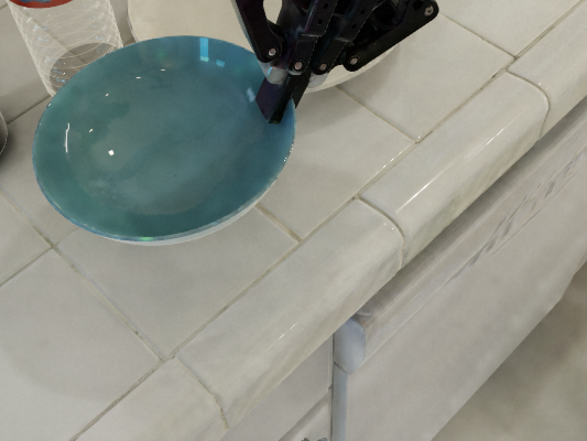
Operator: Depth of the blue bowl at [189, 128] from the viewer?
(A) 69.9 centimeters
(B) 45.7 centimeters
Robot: (B) 45.7 centimeters
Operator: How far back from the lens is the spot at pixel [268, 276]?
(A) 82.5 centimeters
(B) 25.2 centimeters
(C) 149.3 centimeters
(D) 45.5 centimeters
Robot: (D) 45.5 centimeters
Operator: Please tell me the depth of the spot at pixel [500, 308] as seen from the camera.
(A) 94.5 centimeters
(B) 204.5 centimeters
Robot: (A) 94.5 centimeters
